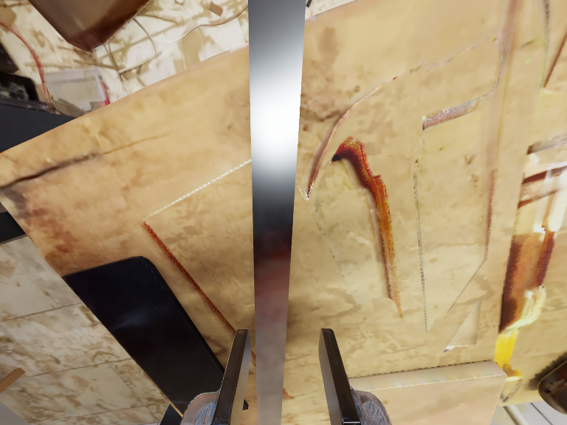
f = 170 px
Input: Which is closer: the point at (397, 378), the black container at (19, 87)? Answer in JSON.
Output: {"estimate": "point at (397, 378)"}
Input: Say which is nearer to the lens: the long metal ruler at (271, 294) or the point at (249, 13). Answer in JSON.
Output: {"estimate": "point at (249, 13)"}
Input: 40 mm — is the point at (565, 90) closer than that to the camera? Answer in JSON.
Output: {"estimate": false}
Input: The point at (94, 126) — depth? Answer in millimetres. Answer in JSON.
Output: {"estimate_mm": 99}
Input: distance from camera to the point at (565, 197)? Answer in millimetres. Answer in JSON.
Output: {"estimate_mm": 106}
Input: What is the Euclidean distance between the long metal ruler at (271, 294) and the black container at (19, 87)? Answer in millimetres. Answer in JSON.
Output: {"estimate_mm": 1070}
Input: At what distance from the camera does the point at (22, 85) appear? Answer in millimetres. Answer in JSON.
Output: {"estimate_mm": 578}
